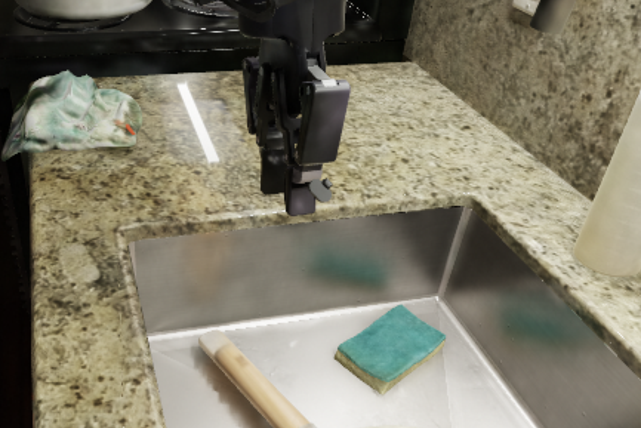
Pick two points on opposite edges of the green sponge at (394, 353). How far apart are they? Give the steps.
True span ~ 7.2 cm
Endpoints: (371, 323), (409, 373)
Apparent span = sqrt((409 - 371)**2 + (373 - 323)**2) = 63 px
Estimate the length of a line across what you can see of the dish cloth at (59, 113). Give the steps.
True span ~ 16.3 cm
Endpoints: (12, 118), (139, 105)
Apparent span = sqrt((139 - 12)**2 + (118 - 105)**2) = 128 px
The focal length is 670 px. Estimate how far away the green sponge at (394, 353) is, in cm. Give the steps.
Distance = focal length * true span / apparent span = 670 * 7.2 / 63 = 76.6 cm
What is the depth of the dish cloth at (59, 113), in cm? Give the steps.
Distance = focal length * true span / apparent span = 670 * 16.3 / 128 = 85.3 cm
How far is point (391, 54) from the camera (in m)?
1.092
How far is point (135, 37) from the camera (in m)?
0.973
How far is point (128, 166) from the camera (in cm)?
76.6
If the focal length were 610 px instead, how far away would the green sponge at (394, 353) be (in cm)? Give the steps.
Distance = focal length * true span / apparent span = 610 * 7.2 / 63 = 69.7 cm
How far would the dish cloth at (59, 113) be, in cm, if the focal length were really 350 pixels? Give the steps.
Distance = focal length * true span / apparent span = 350 * 16.3 / 128 = 44.6 cm
